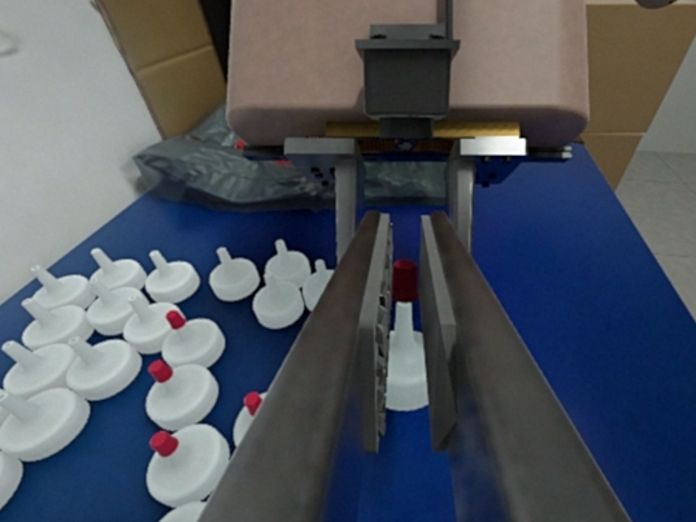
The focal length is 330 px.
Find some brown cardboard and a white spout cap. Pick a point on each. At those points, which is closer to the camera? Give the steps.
Brown cardboard: at (153, 25), depth ~ 36.4 cm
White spout cap: at (173, 275), depth ~ 25.0 cm
Depths: 25.0 < 36.4
Closer: white spout cap
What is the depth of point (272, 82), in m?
0.122
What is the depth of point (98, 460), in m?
0.174
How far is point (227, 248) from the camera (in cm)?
29.8
